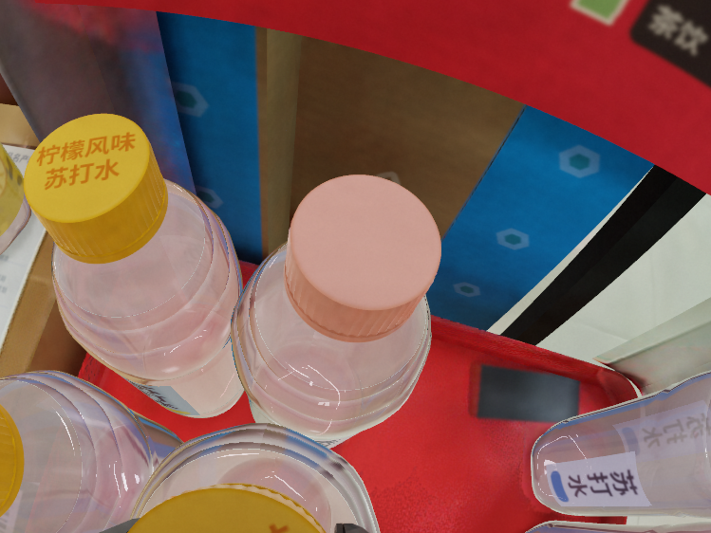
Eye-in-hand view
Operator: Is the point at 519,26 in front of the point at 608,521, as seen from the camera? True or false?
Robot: true
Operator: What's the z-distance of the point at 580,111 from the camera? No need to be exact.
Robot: 4 inches
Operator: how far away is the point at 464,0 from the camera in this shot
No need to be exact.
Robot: 3 inches
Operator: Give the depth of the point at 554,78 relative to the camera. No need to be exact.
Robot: 4 inches
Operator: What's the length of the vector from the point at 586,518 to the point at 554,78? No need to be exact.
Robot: 11 inches
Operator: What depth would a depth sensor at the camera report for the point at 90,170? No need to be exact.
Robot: 4 inches
